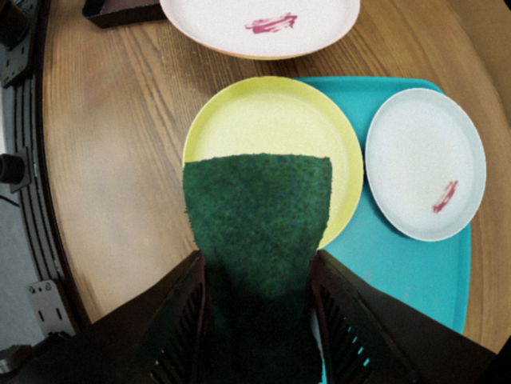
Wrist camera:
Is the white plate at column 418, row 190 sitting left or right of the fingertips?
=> right
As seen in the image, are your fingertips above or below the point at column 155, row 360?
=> above
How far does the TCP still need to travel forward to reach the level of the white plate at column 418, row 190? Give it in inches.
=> 6.3 inches
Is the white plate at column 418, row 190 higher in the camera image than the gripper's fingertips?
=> yes
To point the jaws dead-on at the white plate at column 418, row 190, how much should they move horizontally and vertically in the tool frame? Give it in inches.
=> right by 7.8 inches and down by 2.0 inches
